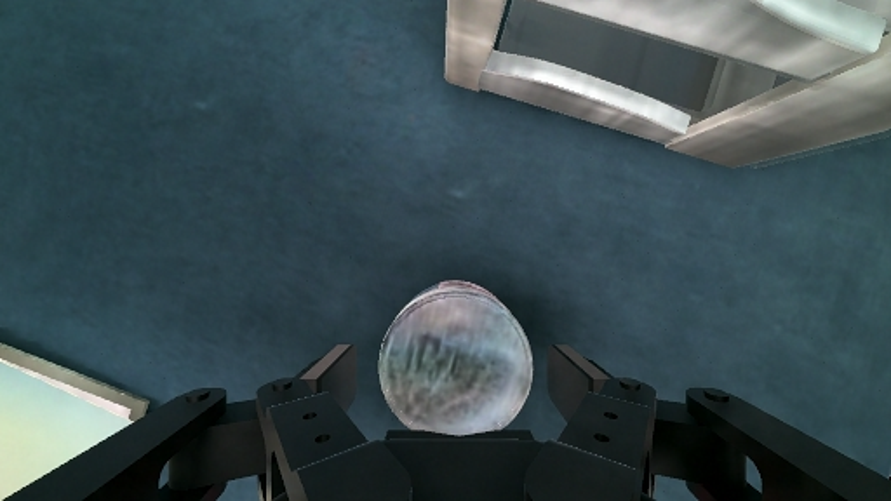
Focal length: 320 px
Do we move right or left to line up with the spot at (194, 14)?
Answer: left
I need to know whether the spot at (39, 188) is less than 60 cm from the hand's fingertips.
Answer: yes
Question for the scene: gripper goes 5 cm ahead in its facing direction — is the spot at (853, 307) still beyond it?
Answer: no
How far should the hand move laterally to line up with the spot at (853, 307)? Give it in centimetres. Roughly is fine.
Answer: right 20 cm
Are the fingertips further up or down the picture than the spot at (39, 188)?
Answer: down
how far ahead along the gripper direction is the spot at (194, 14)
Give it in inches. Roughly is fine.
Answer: 1 in
